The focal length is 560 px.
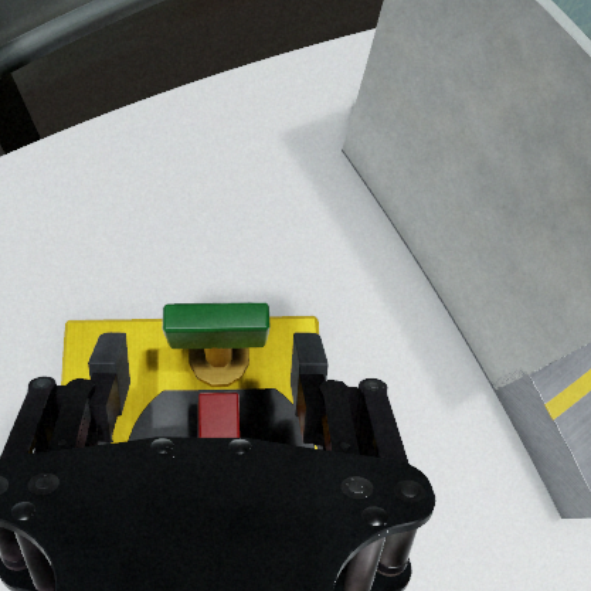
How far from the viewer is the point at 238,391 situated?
21.0 cm

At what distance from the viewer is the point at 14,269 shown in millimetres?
259

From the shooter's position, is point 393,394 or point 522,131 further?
point 393,394

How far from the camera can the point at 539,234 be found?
0.188 meters

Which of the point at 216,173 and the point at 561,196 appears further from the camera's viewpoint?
the point at 216,173

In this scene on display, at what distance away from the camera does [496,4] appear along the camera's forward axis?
0.153m

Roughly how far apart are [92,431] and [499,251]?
0.542 feet

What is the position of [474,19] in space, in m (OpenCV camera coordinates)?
(0.062, -0.091, 0.165)

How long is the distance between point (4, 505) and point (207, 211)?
21.0 cm

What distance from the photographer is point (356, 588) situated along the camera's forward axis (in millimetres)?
101

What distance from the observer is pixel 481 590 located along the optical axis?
22.9 cm

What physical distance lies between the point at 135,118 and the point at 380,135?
13.9cm

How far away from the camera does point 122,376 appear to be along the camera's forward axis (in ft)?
0.504

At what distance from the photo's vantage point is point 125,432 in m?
0.209

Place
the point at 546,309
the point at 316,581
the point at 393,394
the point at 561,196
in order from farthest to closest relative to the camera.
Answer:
the point at 393,394 > the point at 546,309 > the point at 561,196 > the point at 316,581

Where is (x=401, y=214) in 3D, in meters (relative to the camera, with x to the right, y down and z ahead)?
(0.053, -0.040, 0.275)

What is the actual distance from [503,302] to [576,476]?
86mm
